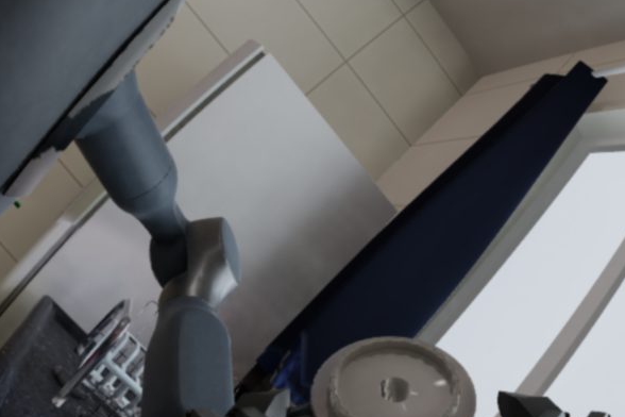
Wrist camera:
* **hand move to pixel x=34, y=171 (centimetres; count right and up and forward as positive):** [-19.0, 10.4, 1.2]
